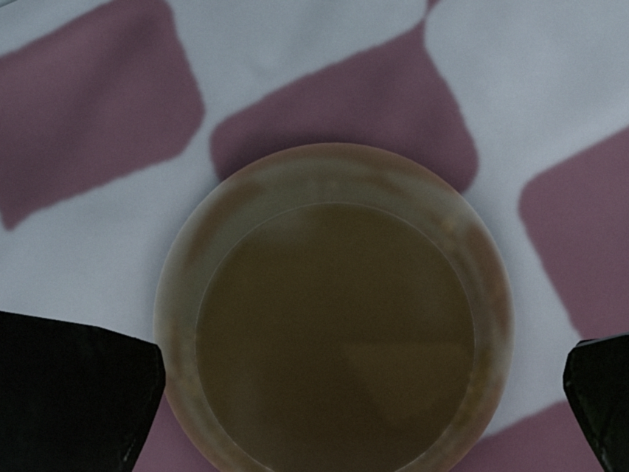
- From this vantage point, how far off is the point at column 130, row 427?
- 96 millimetres.
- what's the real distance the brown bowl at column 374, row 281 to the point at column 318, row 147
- 53 millimetres.
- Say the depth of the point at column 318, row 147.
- 156 millimetres.
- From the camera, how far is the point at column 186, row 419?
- 135 millimetres.
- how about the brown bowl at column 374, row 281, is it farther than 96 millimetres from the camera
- Yes.
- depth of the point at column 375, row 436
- 119 millimetres.
